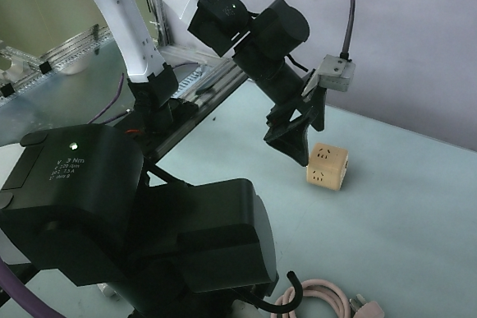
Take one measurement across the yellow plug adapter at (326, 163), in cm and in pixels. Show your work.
True span ≈ 7.3 cm
Edges: (321, 185), (332, 145)
Apparent span = sqrt((332 - 321)^2 + (185 - 145)^2) = 41 px
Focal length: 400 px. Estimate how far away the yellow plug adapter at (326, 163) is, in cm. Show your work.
Distance = focal length * true span / apparent span = 400 * 7.3 / 41 = 71.2 cm
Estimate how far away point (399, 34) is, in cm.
76.0
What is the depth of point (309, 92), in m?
0.590
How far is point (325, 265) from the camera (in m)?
0.597
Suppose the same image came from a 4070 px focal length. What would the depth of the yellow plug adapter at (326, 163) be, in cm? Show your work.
Distance = focal length * true span / apparent span = 4070 * 7.3 / 41 = 724.7 cm
